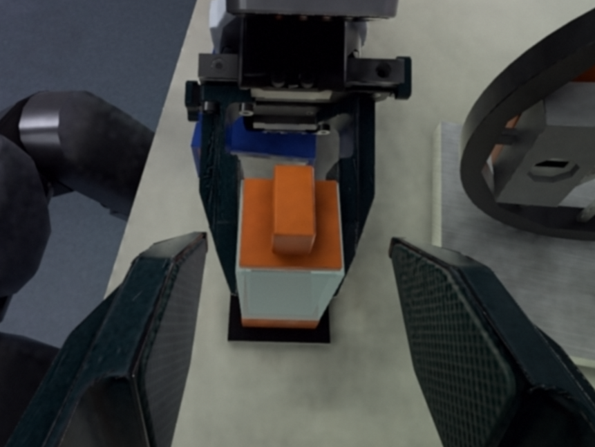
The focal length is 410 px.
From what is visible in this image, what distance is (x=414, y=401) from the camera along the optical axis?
0.19 m

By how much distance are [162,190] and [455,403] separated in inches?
7.47

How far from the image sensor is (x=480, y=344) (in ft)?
0.21

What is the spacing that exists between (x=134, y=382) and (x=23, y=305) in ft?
3.76

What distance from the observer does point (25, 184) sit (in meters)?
0.30

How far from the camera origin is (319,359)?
191 millimetres

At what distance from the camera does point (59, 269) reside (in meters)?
1.01

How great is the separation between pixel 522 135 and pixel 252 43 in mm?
102

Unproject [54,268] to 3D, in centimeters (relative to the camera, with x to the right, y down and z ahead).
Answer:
(-63.8, 11.7, 101.5)

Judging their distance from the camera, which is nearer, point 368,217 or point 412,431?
point 412,431

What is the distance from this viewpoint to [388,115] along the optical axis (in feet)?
0.86

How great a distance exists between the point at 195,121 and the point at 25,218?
206 millimetres

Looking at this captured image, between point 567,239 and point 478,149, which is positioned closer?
point 478,149

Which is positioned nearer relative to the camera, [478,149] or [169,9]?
[478,149]

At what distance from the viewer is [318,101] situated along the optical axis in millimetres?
163

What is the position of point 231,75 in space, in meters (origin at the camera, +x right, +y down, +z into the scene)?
(-0.024, -0.054, 0.145)

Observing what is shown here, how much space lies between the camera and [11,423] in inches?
10.63
